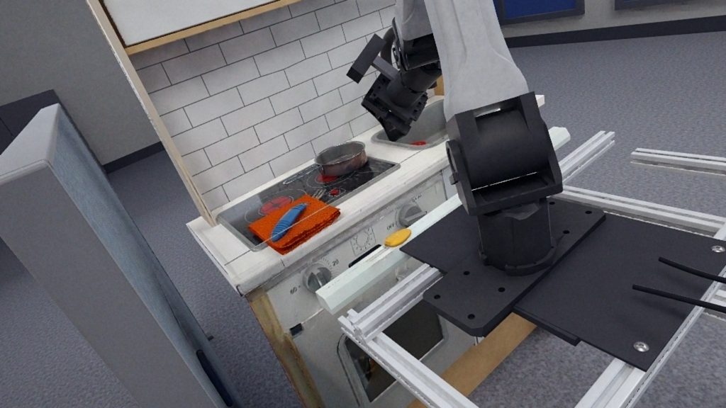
Based on this photo, what's the distance between the silver metal pot at <346, 154> and pixel <677, 374>?
A) 86.8cm
B) 56.9cm
-> A
Guess how far the silver metal pot at <346, 154> is from the lens.
A) 41.7cm
B) 78.8cm
-> B
Q: distance between pixel <135, 387> and pixel <466, 193>?
A) 31.2cm
B) 16.8cm
-> A
